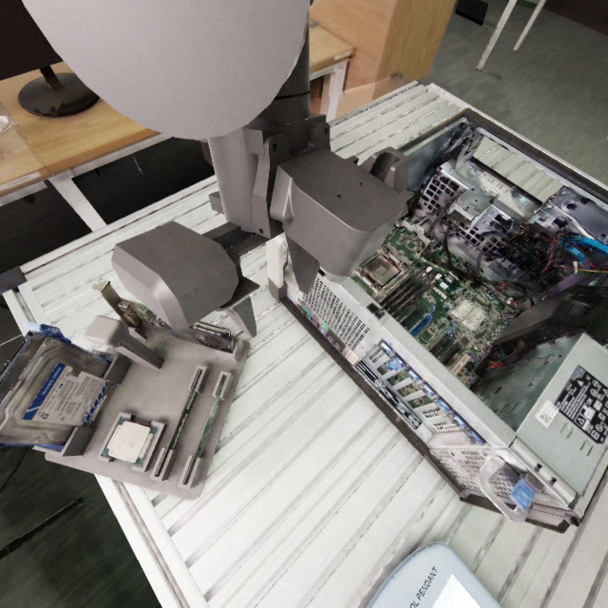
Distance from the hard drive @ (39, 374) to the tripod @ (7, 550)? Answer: 0.939 m
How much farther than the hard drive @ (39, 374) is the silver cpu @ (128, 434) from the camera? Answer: 0.084 m
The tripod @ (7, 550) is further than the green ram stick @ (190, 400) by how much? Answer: 0.381 m
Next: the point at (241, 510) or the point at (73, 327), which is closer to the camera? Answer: the point at (241, 510)
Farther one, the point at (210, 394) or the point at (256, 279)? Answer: the point at (256, 279)
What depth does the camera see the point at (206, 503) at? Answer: 0.374 m
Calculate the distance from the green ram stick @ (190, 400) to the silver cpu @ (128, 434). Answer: 0.085 m
